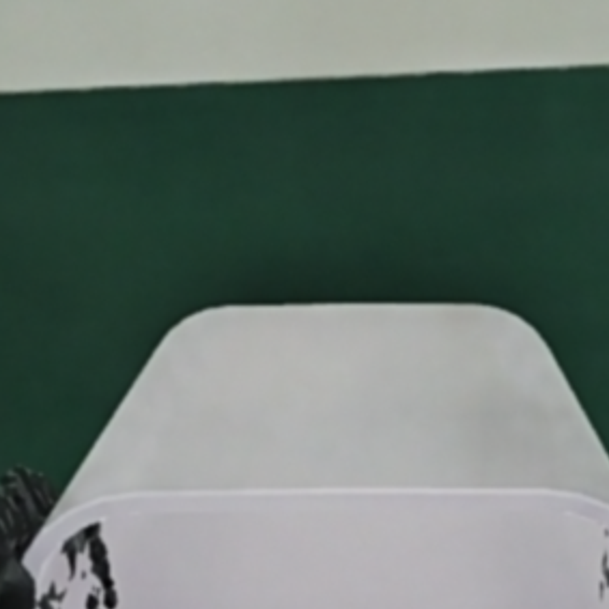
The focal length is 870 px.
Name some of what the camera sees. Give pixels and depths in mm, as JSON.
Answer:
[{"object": "empty white housing", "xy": [270, 455], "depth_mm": 63}]

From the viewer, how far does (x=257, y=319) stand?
0.093 m

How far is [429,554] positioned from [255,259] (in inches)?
1.92

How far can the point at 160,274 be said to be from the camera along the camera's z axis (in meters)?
0.124

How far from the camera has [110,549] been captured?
0.079 metres

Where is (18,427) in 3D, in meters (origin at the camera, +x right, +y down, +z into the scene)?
(-0.043, 0.019, 0.133)

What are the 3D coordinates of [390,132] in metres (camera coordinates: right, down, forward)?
(0.011, -0.022, 0.116)

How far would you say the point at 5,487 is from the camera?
0.204 feet

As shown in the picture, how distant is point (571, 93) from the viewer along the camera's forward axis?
0.370 ft

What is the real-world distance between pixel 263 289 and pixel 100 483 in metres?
0.064

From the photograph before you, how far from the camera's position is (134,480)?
2.38 inches

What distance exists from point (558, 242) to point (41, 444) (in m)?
0.081

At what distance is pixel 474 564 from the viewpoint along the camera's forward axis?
0.301 ft

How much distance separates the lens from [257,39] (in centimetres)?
11.4
